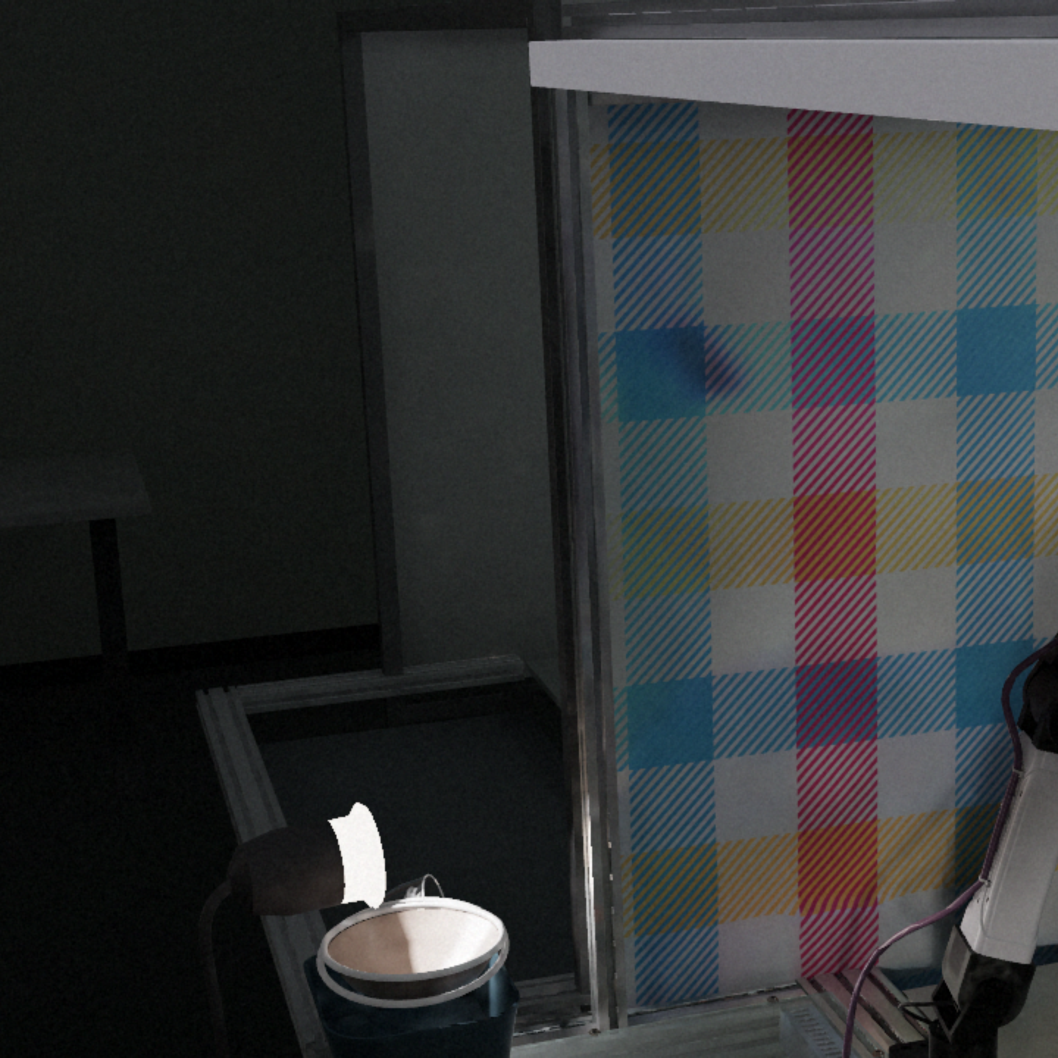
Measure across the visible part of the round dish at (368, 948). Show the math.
Physical span ≈ 17.9 cm
Edges: (317, 952), (508, 952)
Span in pixels = 508 - 317 = 191 px
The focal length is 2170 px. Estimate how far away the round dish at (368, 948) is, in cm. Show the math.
Depth = focal length × physical span / span in pixels = 2170 × 17.9 / 191 = 203.4 cm
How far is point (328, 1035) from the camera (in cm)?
200.6
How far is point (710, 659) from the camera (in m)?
2.146
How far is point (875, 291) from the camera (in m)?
2.118
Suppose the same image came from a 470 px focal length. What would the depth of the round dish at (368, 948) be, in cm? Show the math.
Depth = focal length × physical span / span in pixels = 470 × 17.9 / 191 = 44.0 cm
